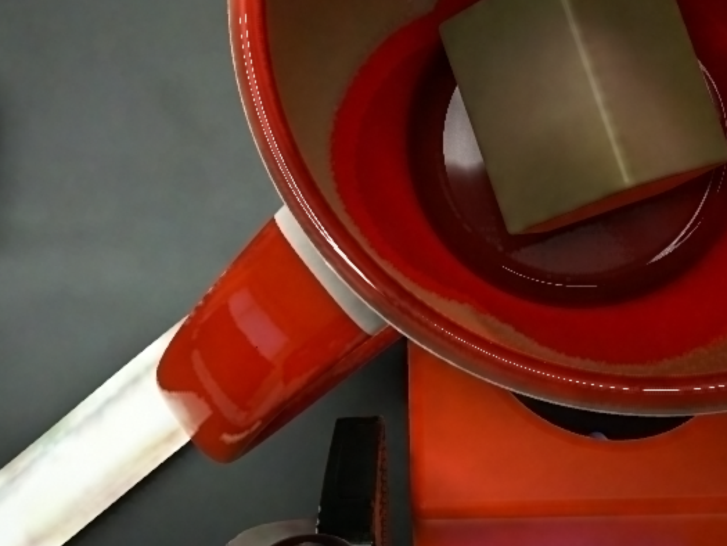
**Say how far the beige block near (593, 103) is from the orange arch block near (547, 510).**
0.067 m or so.

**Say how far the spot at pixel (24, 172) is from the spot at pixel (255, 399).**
0.123 m or so.

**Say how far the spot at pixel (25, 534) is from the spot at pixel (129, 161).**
0.081 m or so.

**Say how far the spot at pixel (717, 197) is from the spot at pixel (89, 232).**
0.131 m or so.

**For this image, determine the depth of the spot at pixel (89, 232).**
Depth: 0.231 m.

